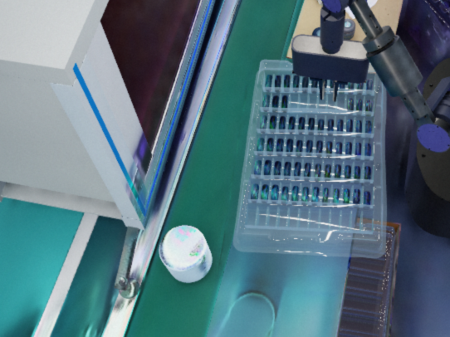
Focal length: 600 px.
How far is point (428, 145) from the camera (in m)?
1.207
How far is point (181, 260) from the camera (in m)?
1.218
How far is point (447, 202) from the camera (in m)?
1.841
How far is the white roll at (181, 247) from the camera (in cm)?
132.6
